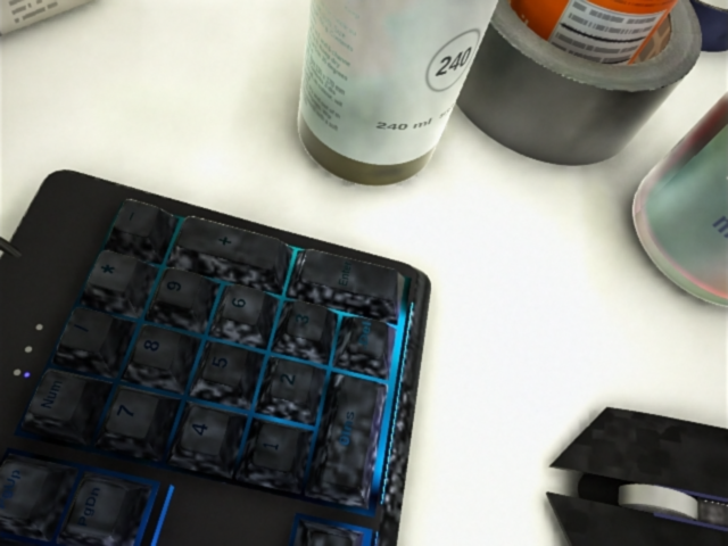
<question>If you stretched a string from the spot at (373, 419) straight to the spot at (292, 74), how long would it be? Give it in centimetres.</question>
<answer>Roughly 16 cm.</answer>
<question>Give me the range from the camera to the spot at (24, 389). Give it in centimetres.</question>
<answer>Roughly 16 cm.</answer>
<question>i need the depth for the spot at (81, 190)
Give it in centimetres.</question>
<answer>Roughly 19 cm.</answer>
